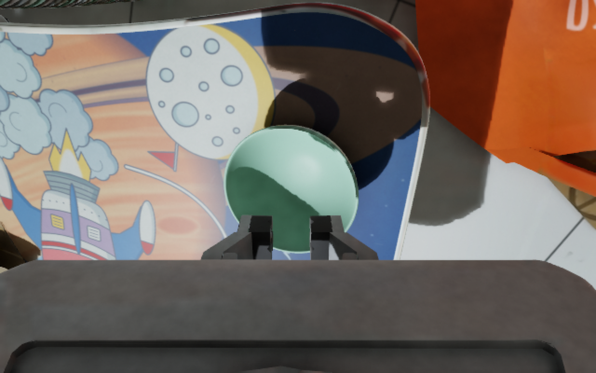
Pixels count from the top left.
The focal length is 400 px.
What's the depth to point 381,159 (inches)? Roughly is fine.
9 inches
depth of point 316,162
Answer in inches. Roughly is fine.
9 inches
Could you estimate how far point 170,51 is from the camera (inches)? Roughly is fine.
9 inches
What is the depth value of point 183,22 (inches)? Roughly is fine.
9 inches
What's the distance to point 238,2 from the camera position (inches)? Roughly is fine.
18 inches
